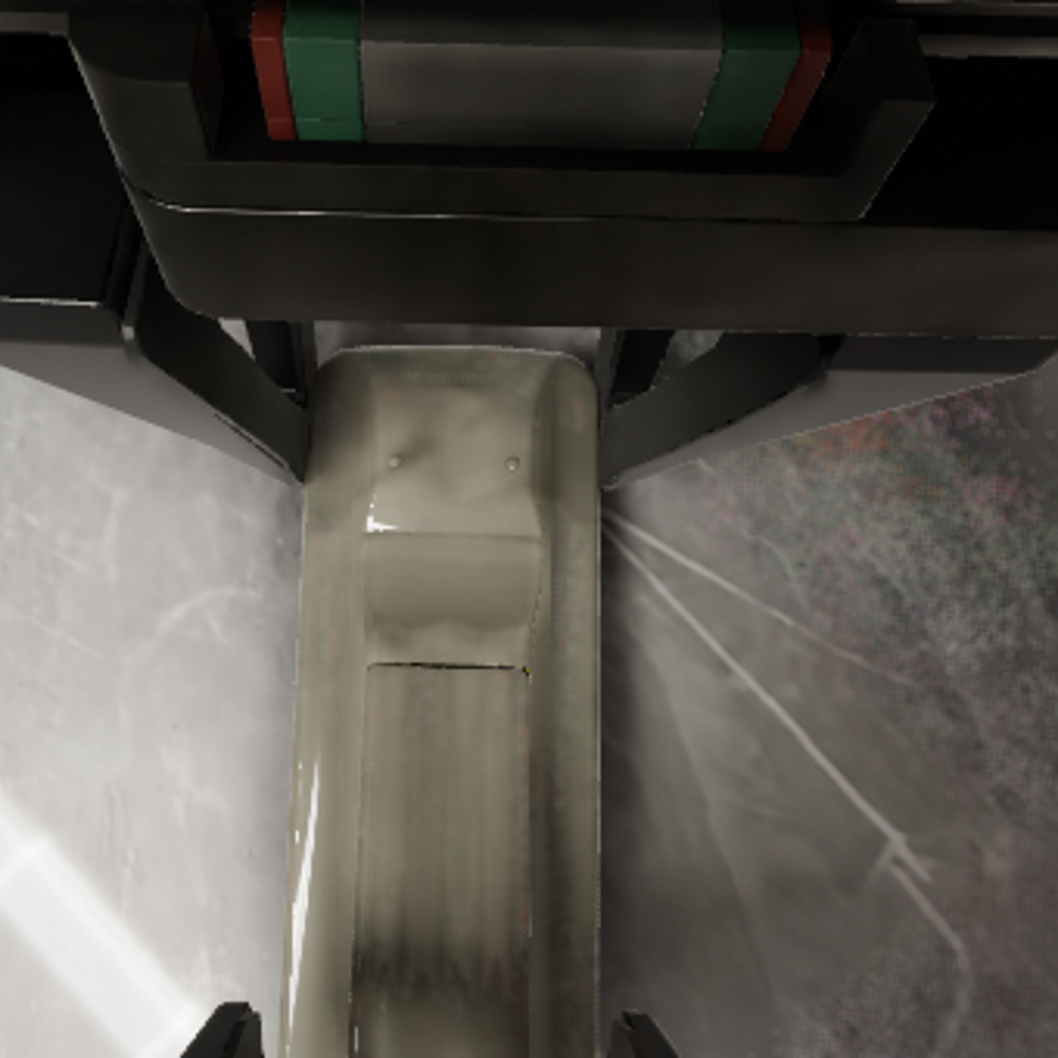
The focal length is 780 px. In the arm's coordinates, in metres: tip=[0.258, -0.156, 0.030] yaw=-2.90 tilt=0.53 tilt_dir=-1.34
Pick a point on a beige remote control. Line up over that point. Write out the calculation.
Beige remote control: pixel (430, 493)
Spot straight below the gripper: (431, 1009)
Error right in the picture ≈ -0.003 m
Error up in the picture ≈ 0.073 m
Picture right, in the arm's axes = (cos(yaw), sin(yaw)) = (cos(-2.90), sin(-2.90)) = (-0.971, -0.239)
Picture up, in the arm's axes = (-sin(yaw), cos(yaw)) = (0.239, -0.971)
Move = error right × picture right + error up × picture up = -0.003 × (-0.971, -0.239) + 0.073 × (0.239, -0.971) = (0.020, -0.070) m
Target = tip + move = (0.258, -0.156) + (0.020, -0.070) = (0.278, -0.226) m
Distance to move = √(0.020² + (-0.070)²) = 0.073 m
Lined up before the move (within 0.02 m)? 0.073 ≥ 0.02, so no
